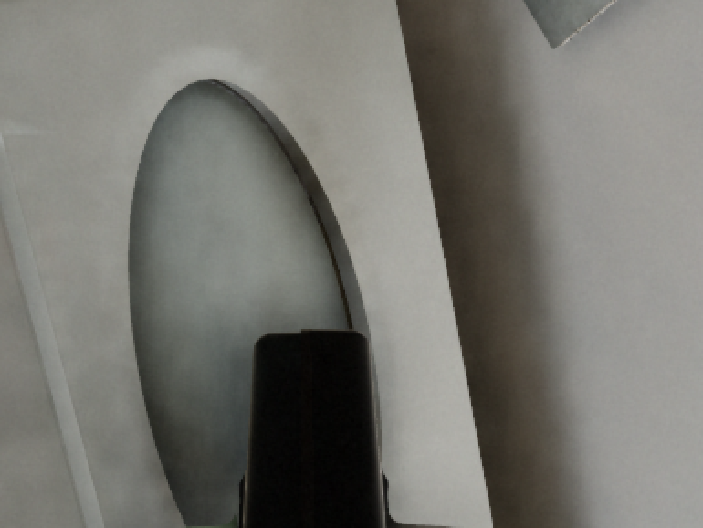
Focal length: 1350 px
<question>What is the depth value of the point at 627,137 in cm? Roughly is fine.</question>
<answer>I'd estimate 15 centimeters.</answer>
<question>Does the point at 541,198 appear deeper in the image than the point at 260,141? Return a boolean.</question>
<answer>True</answer>
<question>Say the depth of the point at 687,306. Report lengths in cm. Roughly is fine.</question>
<answer>I'd estimate 15 centimeters.</answer>
<question>How far from the camera would you say the point at 501,141 is in cm? Roughly is fine.</question>
<answer>I'd estimate 17 centimeters.</answer>
<question>Quick sanity check: the point at 170,273 more than 30 centimeters out from the camera? Return a boolean.</question>
<answer>False</answer>
<question>How far away does the point at 404,335 sit from the point where this was shot in cm? Roughly is fine.</question>
<answer>Approximately 16 centimeters.</answer>
